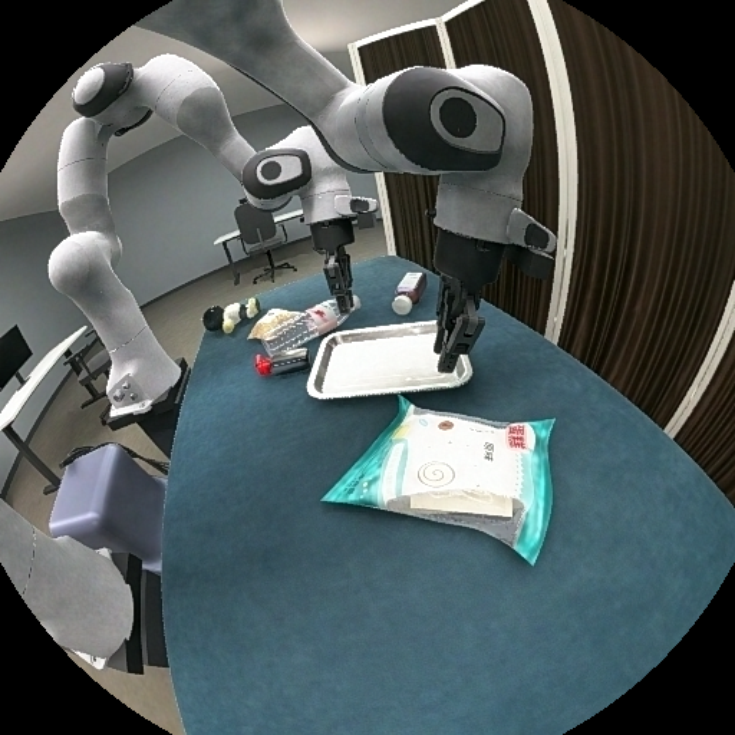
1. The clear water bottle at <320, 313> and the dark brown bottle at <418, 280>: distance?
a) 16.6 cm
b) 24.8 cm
b) 24.8 cm
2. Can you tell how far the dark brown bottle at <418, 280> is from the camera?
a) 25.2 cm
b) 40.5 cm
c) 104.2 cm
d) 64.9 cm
d) 64.9 cm
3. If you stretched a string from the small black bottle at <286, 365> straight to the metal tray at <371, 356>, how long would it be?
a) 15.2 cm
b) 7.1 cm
a) 15.2 cm
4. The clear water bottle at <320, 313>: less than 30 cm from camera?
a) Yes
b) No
b) No
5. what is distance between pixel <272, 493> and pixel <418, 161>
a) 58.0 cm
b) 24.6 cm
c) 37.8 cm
c) 37.8 cm
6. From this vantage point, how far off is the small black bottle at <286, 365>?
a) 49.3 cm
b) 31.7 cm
a) 49.3 cm
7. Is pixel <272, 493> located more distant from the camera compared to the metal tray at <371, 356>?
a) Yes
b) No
b) No
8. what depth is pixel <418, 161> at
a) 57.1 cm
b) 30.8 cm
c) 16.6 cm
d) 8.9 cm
c) 16.6 cm
